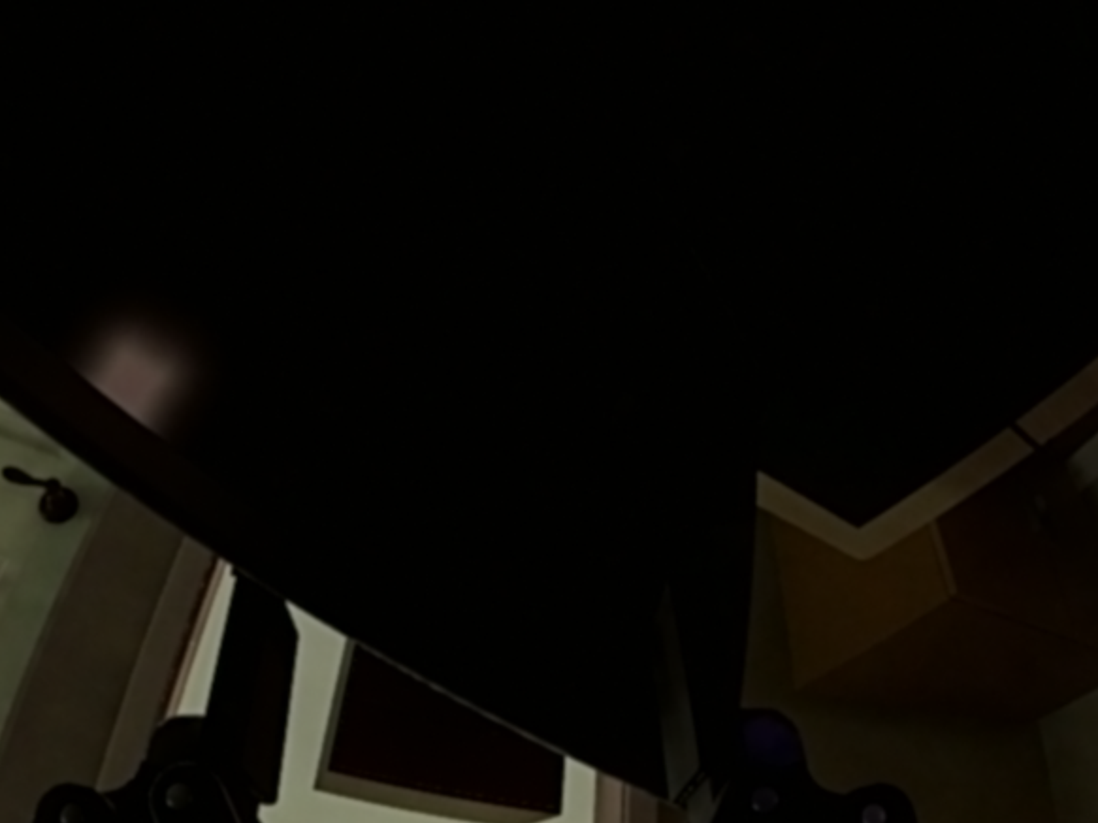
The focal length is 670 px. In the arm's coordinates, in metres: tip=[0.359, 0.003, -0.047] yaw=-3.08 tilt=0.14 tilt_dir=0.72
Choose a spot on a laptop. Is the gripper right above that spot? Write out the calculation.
Laptop: at (460, 317)
Going straight down, the gripper lands at: (484, 490)
Gap right in the image ~ -0.009 m
Gap up in the image ~ 0.022 m
Image right, in the arm's axes = (cos(yaw), sin(yaw)) = (cos(-3.08), sin(-3.08)) = (-0.998, -0.062)
Image up, in the arm's axes = (-sin(yaw), cos(yaw)) = (0.062, -0.998)
Move = gap right * image right + gap up * image up = -0.009 * (-0.998, -0.062) + 0.022 * (0.062, -0.998) = (0.010, -0.021) m
New position = tip + move = (0.359, 0.003) + (0.010, -0.021) = (0.369, -0.018) m
Length of the move = sqrt(0.010**2 + (-0.021)**2) = 0.023 m
Lined up (within 0.02 m)? 0.023 >= 0.02, so no
